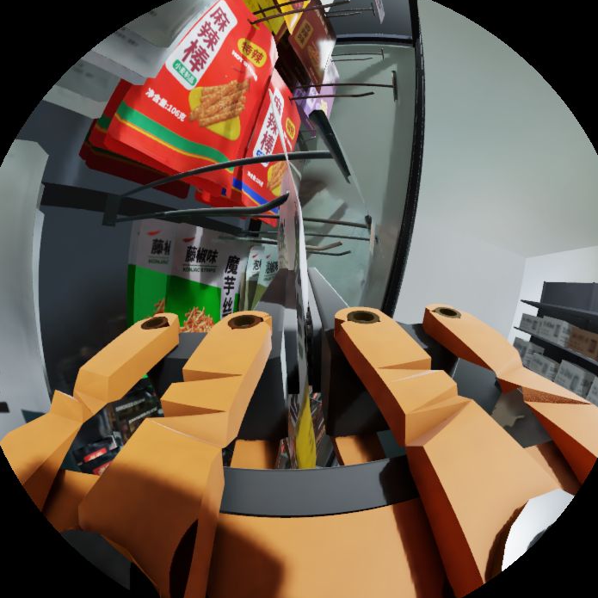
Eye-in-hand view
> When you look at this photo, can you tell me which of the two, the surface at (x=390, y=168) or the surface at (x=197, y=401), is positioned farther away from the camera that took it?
The surface at (x=390, y=168), I'd say.
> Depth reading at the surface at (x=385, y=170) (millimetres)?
About 503 millimeters.
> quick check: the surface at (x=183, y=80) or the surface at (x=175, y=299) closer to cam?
The surface at (x=183, y=80) is closer to the camera.
